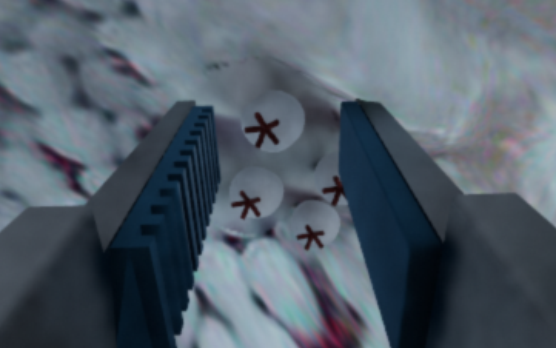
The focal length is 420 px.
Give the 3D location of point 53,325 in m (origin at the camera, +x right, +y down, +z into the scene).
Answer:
(-0.016, 0.011, 0.031)

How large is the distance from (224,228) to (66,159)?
0.150ft

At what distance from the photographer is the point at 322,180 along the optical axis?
0.106m

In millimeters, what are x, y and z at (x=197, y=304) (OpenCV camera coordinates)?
(-23, 38, 123)

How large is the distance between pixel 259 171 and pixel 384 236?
0.212 ft

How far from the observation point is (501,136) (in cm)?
9.3

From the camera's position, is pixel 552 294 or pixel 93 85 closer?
pixel 552 294

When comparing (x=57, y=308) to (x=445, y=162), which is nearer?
(x=57, y=308)

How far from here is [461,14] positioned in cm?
7.8

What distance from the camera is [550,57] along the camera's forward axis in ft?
0.263

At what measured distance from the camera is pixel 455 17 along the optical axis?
78mm

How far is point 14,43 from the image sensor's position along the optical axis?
9.4cm

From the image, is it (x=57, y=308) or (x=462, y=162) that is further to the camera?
(x=462, y=162)

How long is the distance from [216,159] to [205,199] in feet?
0.052

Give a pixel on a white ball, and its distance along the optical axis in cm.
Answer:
(265, 191), 10.9 cm

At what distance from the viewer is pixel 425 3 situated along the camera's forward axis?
2.99 inches

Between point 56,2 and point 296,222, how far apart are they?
0.078m

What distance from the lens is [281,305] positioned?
0.402ft
